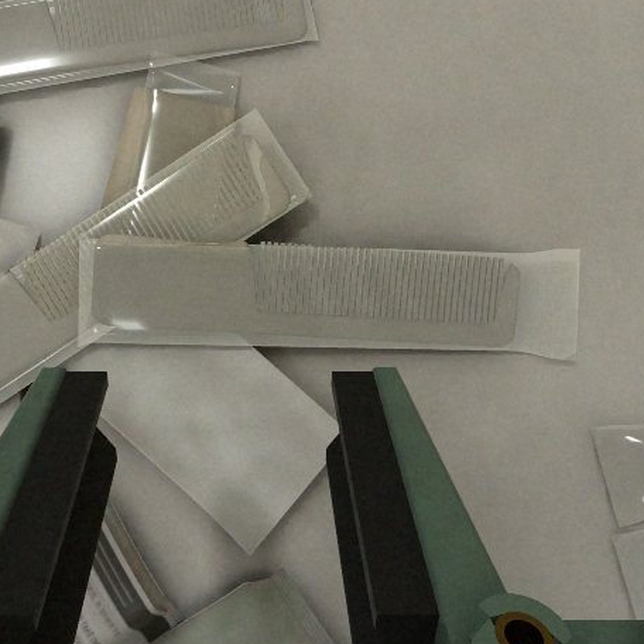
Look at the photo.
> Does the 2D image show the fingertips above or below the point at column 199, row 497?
In the 2D image, the fingertips are above the point at column 199, row 497.
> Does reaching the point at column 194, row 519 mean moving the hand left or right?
The answer is left.
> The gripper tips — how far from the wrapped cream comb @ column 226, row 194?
10.1 centimeters away.
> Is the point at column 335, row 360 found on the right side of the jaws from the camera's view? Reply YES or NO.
YES.
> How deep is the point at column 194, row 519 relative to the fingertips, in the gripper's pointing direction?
Roughly 5.6 centimeters.
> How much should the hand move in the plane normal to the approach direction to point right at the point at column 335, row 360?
Go 3.4 centimeters right and 4.7 centimeters down.
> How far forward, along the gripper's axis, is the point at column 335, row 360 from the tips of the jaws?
Approximately 8.6 centimeters.
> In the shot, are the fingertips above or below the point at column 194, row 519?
The fingertips appear above the point at column 194, row 519 in the shot.
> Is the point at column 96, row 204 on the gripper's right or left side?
That's left.
